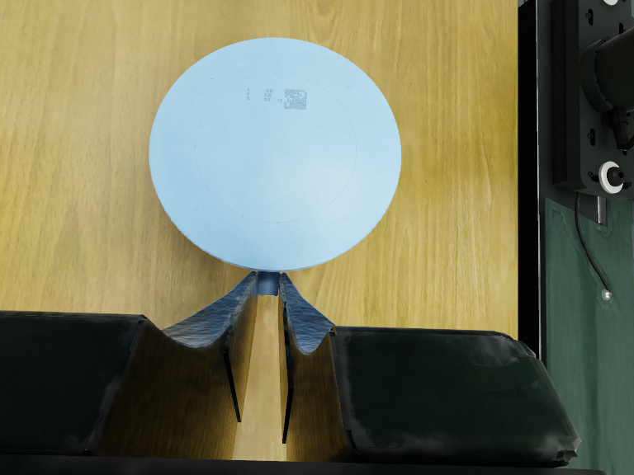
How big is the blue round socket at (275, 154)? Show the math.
True span ≈ 10.4 cm
Endpoints: (188, 68), (361, 240)
Span in pixels = √((361 - 188)² + (240 - 68)²) = 244 px
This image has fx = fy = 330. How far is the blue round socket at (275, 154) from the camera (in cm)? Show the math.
Depth = focal length · true span / span in pixels = 330 · 10.4 / 244 = 14.1 cm
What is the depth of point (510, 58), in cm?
28.9
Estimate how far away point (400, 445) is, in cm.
2.5
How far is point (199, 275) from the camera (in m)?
0.190
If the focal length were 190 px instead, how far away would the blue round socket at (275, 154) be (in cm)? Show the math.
Depth = focal length · true span / span in pixels = 190 · 10.4 / 244 = 8.1 cm
